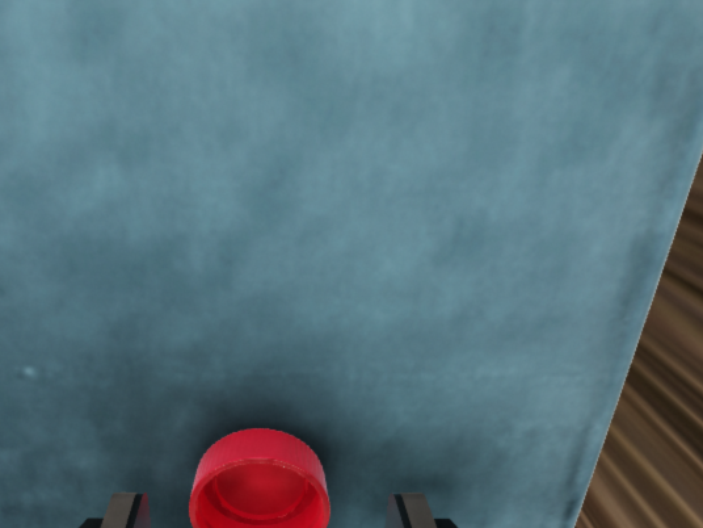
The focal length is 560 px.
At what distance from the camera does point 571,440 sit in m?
0.143

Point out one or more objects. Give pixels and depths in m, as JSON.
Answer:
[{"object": "red cap", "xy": [261, 472], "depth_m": 0.133}]

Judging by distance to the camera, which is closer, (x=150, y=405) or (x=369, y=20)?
(x=369, y=20)

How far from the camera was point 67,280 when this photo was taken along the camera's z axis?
0.112 m

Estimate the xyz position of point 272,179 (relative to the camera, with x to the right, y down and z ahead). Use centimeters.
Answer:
(-1.6, -1.6, 11.1)

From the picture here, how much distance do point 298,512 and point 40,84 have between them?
0.371ft

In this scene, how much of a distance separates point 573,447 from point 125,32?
5.29 inches

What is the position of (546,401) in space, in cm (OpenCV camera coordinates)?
(4.4, 3.3, 13.8)

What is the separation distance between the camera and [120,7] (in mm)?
97

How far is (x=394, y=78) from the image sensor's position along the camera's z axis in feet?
0.354

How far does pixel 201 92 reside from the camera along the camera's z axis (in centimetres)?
10.4

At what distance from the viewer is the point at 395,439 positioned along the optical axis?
137 millimetres

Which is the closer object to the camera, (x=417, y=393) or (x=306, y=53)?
(x=306, y=53)

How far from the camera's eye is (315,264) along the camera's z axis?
0.118 meters

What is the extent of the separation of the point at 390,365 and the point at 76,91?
85 mm

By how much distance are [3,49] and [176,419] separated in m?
0.084

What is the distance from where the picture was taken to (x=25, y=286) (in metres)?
0.111
